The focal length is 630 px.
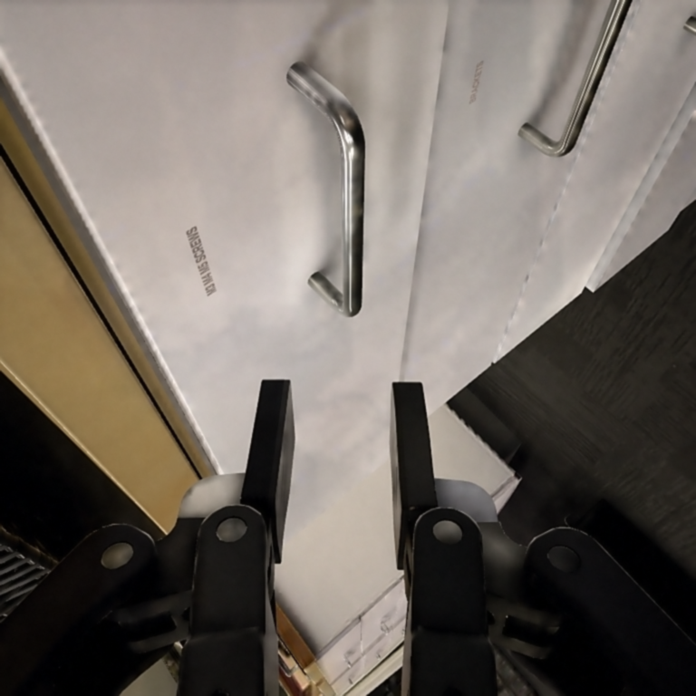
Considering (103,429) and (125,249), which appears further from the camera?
(103,429)

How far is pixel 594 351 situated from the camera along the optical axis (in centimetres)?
135.5

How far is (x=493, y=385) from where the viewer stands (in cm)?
180.2

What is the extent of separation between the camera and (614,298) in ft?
3.994

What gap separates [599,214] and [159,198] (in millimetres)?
428

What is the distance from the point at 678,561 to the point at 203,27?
174.6 centimetres

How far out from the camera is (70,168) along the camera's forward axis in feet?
0.523

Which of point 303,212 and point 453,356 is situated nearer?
point 303,212

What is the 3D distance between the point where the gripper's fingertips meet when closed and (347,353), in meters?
0.200

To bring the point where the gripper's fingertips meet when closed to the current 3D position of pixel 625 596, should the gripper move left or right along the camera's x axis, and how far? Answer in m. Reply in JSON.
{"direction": "right", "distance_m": 0.045}

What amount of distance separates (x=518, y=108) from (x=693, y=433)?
1162 millimetres

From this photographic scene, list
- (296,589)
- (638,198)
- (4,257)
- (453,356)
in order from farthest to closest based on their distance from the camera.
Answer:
(296,589), (638,198), (453,356), (4,257)

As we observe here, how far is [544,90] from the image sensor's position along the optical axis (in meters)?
0.309

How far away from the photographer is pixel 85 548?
10.7cm

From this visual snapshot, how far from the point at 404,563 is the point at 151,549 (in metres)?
0.049

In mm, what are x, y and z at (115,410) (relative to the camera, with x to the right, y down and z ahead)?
(-92, 24, 250)

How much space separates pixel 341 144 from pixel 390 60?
0.162 feet

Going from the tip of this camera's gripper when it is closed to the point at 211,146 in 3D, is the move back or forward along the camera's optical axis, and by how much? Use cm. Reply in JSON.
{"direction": "forward", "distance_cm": 3.1}

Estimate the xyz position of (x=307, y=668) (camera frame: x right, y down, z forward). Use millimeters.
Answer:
(-99, 784, 1551)

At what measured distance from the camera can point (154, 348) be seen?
0.788 feet

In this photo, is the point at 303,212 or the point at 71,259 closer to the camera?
the point at 71,259

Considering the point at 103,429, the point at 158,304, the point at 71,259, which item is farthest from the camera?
the point at 103,429

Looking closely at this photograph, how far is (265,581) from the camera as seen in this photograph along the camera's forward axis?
0.104m

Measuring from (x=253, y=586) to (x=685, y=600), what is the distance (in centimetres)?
173.9

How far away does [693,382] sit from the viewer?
3.866ft

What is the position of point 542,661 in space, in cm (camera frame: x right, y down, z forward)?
(3.5, 5.7, 11.5)

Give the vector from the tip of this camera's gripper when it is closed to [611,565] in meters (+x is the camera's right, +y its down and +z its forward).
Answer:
(0.045, 0.020, -0.050)
